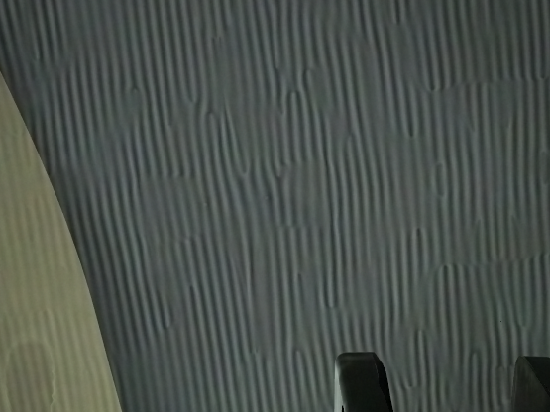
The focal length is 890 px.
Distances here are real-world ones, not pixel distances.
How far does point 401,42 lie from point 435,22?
1.0 cm

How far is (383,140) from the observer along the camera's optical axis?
24.4 centimetres

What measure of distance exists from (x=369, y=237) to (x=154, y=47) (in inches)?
3.07

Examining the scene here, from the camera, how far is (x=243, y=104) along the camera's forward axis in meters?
0.241

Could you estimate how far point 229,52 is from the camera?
0.783 feet

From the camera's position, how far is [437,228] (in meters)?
0.249

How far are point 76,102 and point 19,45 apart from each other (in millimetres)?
21

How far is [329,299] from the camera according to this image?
0.825 ft

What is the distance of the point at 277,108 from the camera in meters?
0.242

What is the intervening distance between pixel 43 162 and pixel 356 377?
0.411 ft

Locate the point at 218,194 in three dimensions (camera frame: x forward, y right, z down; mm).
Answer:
(245, -15, -3)

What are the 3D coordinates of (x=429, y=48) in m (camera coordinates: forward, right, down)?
(0.240, 0.042, -0.042)

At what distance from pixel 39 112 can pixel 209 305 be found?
0.229 ft

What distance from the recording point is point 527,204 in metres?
0.249

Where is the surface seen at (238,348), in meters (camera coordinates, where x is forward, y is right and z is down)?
(0.253, -0.010, 0.040)

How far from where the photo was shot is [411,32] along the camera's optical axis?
23.9 centimetres

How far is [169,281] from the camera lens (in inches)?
9.80

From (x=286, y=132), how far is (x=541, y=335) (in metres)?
0.094
